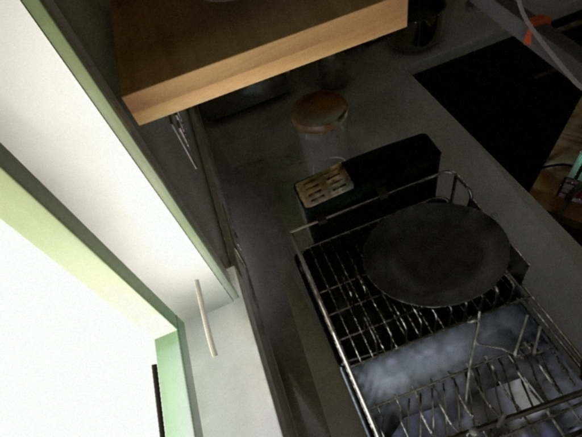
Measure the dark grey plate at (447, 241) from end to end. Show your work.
True span: about 22.8 cm
Endpoints: (362, 254), (510, 254)
Apparent span = 510 - 362 = 148 px
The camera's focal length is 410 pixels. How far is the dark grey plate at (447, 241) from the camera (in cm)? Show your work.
Distance from the camera = focal length * true span / apparent span = 410 * 22.8 / 148 = 63.2 cm
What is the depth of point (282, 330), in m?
0.80
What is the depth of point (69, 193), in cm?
42.1
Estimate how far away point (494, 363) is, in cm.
65.0
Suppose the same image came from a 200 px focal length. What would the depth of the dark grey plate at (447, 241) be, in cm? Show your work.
Distance from the camera = focal length * true span / apparent span = 200 * 22.8 / 148 = 30.8 cm
